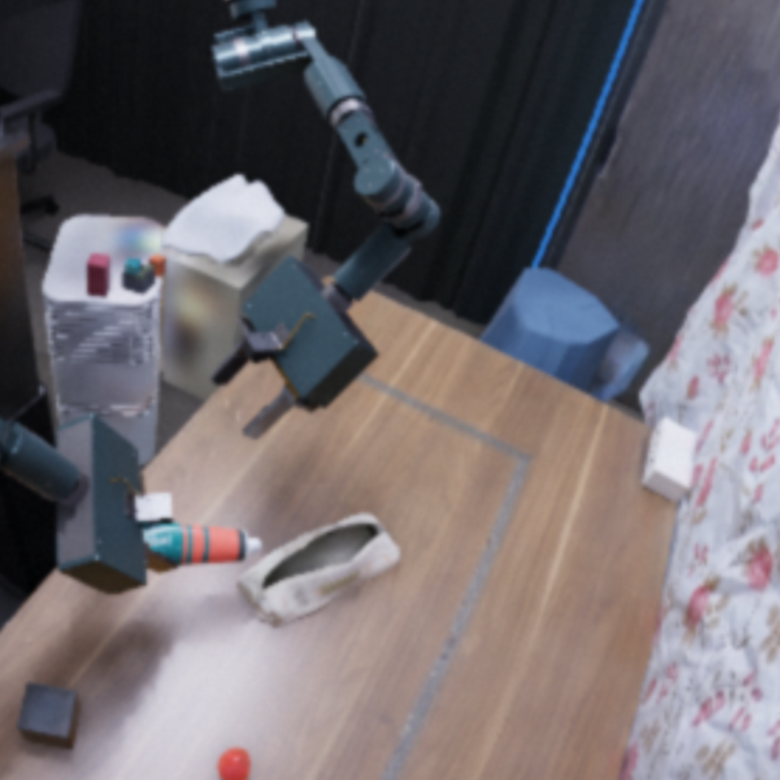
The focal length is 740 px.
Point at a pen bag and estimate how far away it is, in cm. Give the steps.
Position in the image: (319, 553)
Endpoints: (300, 537), (335, 596)
Span in the image = √((335 - 300)² + (596 - 537)²) = 69 px
Physical span ≈ 8.5 cm
Distance = focal length · physical span / span in the image = 740 · 8.5 / 69 = 91.2 cm
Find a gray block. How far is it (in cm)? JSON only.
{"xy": [54, 727], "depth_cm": 68.2}
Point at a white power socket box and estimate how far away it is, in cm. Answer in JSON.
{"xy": [671, 451], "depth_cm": 110.9}
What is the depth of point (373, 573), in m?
0.92
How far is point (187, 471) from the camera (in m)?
1.00
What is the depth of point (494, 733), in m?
0.80
